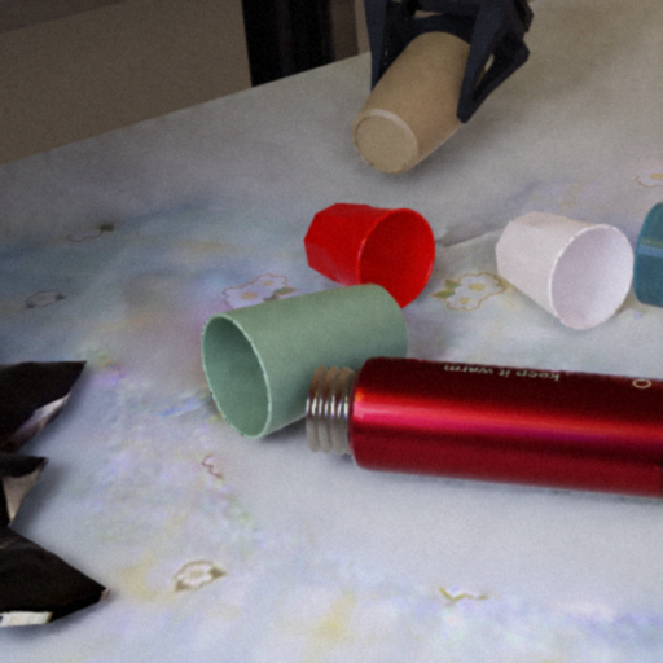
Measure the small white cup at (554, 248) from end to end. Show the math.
Physical size ≈ 8.3 cm
Edge pixels: (515, 218), (622, 301)
Size in the image = √((622 − 515)² + (301 − 218)²) = 135 px
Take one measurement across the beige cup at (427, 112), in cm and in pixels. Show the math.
Physical size ≈ 6.5 cm
Edge pixels: (383, 75), (453, 133)
Size in the image = √((453 − 383)² + (133 − 75)²) = 91 px
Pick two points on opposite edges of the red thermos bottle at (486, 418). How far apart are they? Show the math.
Physical size ≈ 6.1 cm
Edge pixels: (482, 482), (491, 365)
Size in the image = √((491 − 482)² + (482 − 365)²) = 117 px
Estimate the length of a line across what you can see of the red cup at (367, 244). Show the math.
Physical size ≈ 8.2 cm
Edge pixels: (310, 223), (432, 268)
Size in the image = √((432 − 310)² + (268 − 223)²) = 130 px
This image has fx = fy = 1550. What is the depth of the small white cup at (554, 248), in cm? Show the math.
Depth = focal length × physical size / size in the image = 1550 × 8.3 / 135 = 95.3 cm
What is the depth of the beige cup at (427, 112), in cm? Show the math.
Depth = focal length × physical size / size in the image = 1550 × 6.5 / 91 = 110.7 cm
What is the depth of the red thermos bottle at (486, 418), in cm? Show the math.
Depth = focal length × physical size / size in the image = 1550 × 6.1 / 117 = 80.8 cm
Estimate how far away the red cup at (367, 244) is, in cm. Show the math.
Depth = focal length × physical size / size in the image = 1550 × 8.2 / 130 = 97.8 cm
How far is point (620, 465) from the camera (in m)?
0.77
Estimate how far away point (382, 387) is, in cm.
80.4
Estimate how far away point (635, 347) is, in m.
0.92
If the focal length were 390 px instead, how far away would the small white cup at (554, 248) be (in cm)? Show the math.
Depth = focal length × physical size / size in the image = 390 × 8.3 / 135 = 24.0 cm
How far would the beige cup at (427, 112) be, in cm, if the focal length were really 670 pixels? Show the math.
Depth = focal length × physical size / size in the image = 670 × 6.5 / 91 = 47.9 cm
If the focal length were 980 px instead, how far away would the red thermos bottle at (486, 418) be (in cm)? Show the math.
Depth = focal length × physical size / size in the image = 980 × 6.1 / 117 = 51.1 cm
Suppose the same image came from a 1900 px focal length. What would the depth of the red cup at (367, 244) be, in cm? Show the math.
Depth = focal length × physical size / size in the image = 1900 × 8.2 / 130 = 119.8 cm
